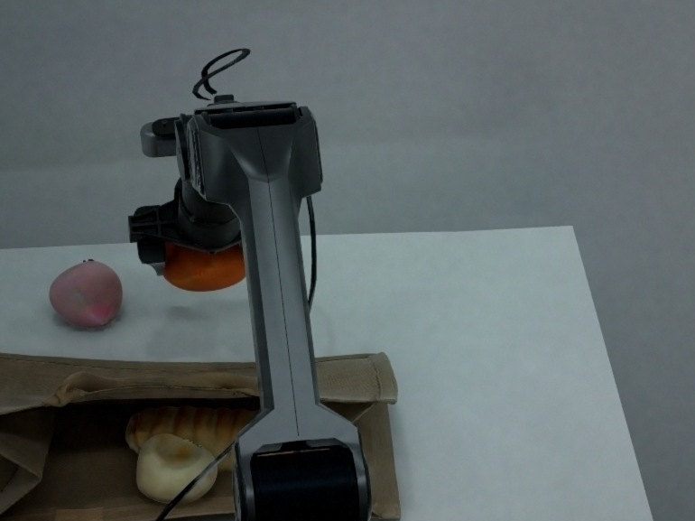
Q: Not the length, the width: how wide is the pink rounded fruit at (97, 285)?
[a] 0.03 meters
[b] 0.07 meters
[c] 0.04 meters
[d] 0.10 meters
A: b
